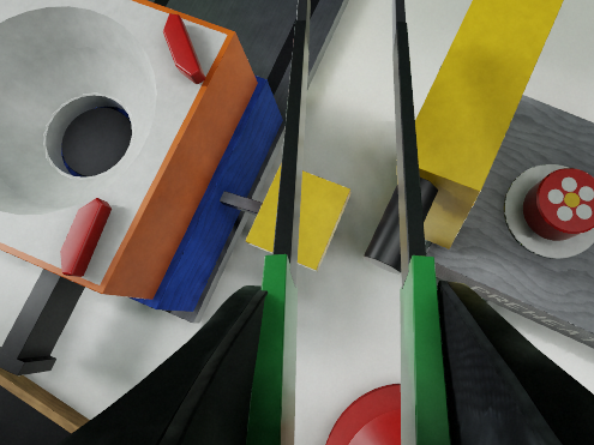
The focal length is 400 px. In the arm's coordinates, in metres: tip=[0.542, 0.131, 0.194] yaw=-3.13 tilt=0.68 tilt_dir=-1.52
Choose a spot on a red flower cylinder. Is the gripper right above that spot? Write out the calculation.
Red flower cylinder: at (555, 198)
Spot straight below the gripper: (358, 320)
Error right in the picture: about 0.104 m
Error up in the picture: about 0.063 m
Picture right, in the arm's axes = (cos(yaw), sin(yaw)) = (cos(-3.13), sin(-3.13)) = (-1.000, -0.012)
Picture up, in the arm's axes = (-sin(yaw), cos(yaw)) = (0.012, -1.000)
Move = error right * picture right + error up * picture up = 0.104 * (-1.000, -0.012) + 0.063 * (0.012, -1.000) = (-0.103, -0.064) m
Goal = tip + move = (0.542, 0.131) + (-0.103, -0.064) = (0.439, 0.067) m
Distance to move = sqrt((-0.103)^2 + (-0.064)^2) = 0.121 m
Lined up (within 0.02 m)? 0.121 >= 0.02, so no
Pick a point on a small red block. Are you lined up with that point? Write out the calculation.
Small red block: at (81, 229)
Spot straight below the gripper: (358, 320)
Error right in the picture: about -0.116 m
Error up in the picture: about 0.037 m
Picture right, in the arm's axes = (cos(yaw), sin(yaw)) = (cos(-3.13), sin(-3.13)) = (-1.000, -0.012)
Picture up, in the arm's axes = (-sin(yaw), cos(yaw)) = (0.012, -1.000)
Move = error right * picture right + error up * picture up = -0.116 * (-1.000, -0.012) + 0.037 * (0.012, -1.000) = (0.116, -0.036) m
Goal = tip + move = (0.542, 0.131) + (0.116, -0.036) = (0.658, 0.095) m
Distance to move = sqrt(0.116^2 + (-0.036)^2) = 0.121 m
Lined up (within 0.02 m)? 0.121 >= 0.02, so no
